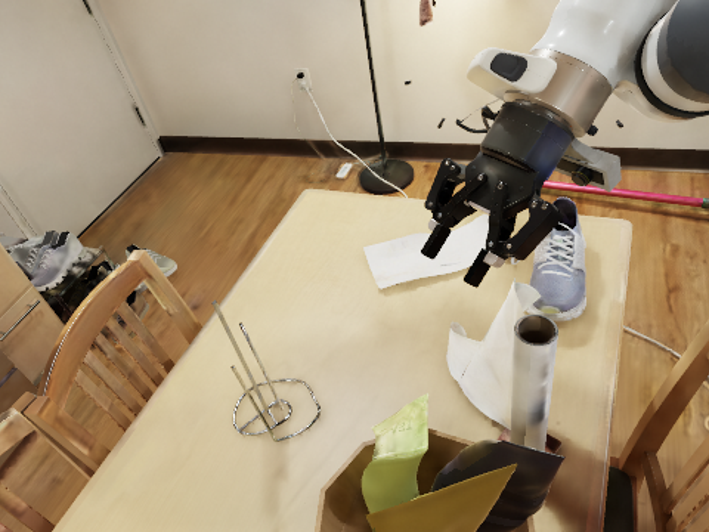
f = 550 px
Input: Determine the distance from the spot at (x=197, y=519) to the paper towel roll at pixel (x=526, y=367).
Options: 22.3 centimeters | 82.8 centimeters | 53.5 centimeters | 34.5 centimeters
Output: 53.5 centimeters
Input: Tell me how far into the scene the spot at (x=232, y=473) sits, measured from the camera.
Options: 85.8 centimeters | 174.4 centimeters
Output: 85.8 centimeters
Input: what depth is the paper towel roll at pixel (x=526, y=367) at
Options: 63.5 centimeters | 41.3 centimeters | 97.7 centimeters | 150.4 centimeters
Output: 63.5 centimeters
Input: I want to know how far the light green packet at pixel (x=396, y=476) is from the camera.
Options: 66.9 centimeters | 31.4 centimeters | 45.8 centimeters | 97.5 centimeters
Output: 66.9 centimeters
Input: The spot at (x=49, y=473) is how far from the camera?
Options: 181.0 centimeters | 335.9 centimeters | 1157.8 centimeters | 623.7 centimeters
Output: 181.0 centimeters
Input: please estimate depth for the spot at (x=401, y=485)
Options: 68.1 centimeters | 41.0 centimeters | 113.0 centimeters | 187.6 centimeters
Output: 68.1 centimeters
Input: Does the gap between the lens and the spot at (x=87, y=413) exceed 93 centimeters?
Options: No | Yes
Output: Yes
